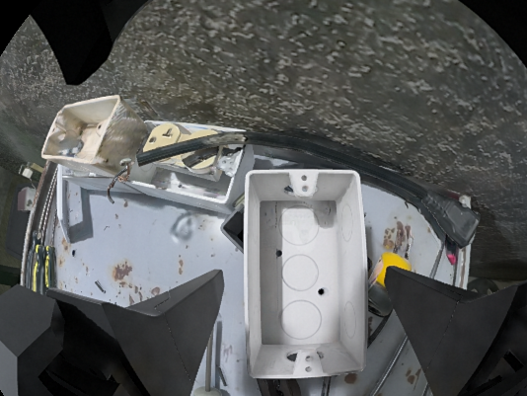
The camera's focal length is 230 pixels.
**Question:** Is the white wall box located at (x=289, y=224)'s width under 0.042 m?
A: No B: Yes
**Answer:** A

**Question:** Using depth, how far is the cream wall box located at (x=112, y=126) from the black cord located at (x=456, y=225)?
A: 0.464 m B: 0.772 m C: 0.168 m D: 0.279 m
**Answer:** D

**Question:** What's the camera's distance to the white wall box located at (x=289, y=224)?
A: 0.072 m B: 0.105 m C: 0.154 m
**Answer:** C

